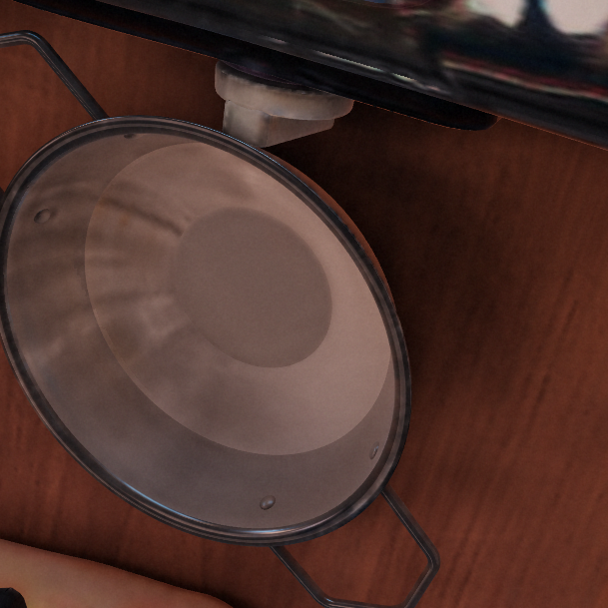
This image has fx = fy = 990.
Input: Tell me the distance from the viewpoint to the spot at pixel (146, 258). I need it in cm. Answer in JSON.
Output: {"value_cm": 23.5}
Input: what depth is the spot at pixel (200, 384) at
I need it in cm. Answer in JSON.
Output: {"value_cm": 24.3}
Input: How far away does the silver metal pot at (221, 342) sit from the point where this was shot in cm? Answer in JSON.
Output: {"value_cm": 23.9}
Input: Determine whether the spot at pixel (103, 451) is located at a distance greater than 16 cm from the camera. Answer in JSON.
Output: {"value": true}
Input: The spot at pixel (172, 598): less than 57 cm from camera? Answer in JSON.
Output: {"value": true}
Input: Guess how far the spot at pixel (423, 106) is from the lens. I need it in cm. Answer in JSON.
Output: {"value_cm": 16.2}
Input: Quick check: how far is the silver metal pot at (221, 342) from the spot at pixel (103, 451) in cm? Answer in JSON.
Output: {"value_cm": 3.7}
